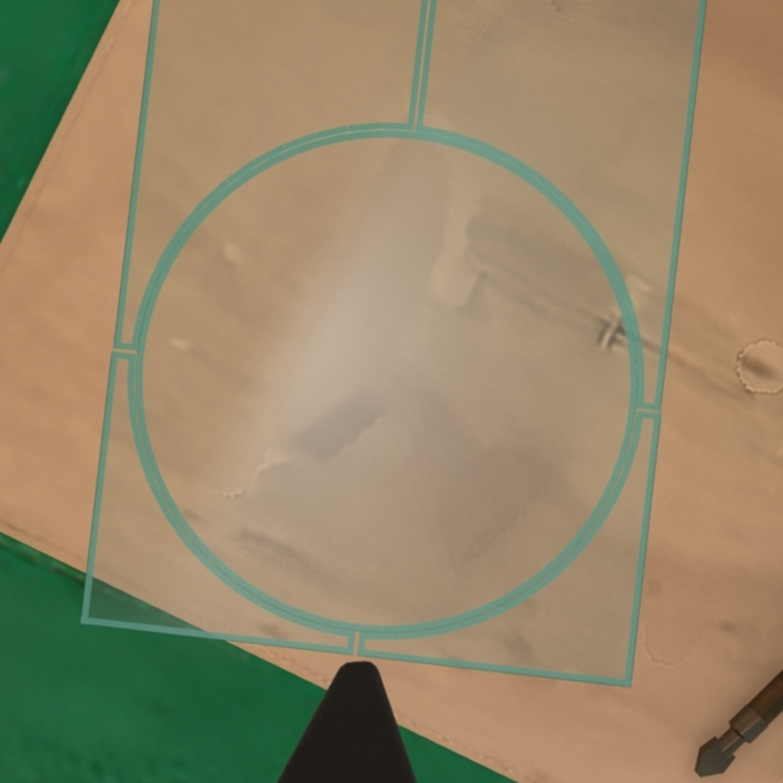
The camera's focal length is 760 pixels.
pre-approach gripper alignment for the dark brown glass cutter = 0.13 m to the right, 0.13 m down.
the clear glass offcut at pixel column 588, row 626 along-axis offset from fingertips = 0.14 m.
end effector tip to the clear glass disc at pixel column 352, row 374 distance = 0.18 m.
the dark brown glass cutter z-depth = 0.27 m.
the clear glass offcut at pixel column 588, row 626 left-right relation to gripper = Right.
